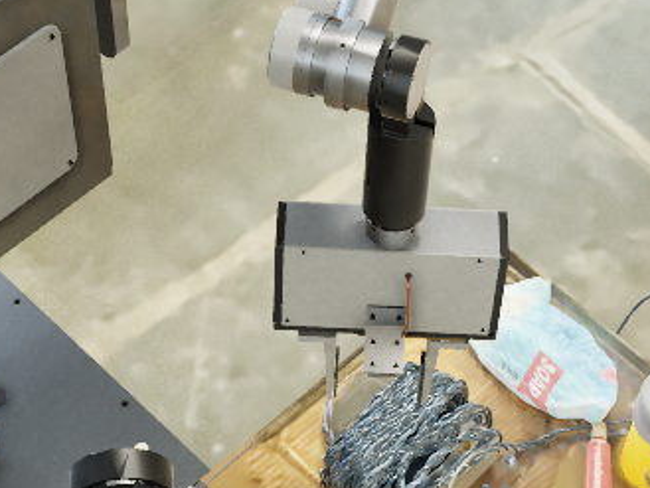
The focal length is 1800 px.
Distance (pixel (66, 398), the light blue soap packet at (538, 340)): 89 cm
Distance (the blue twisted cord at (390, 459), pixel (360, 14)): 42 cm
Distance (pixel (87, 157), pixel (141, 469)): 67 cm
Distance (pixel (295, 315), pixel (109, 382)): 104 cm
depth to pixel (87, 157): 149 cm
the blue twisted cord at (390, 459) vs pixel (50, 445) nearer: the blue twisted cord at (390, 459)
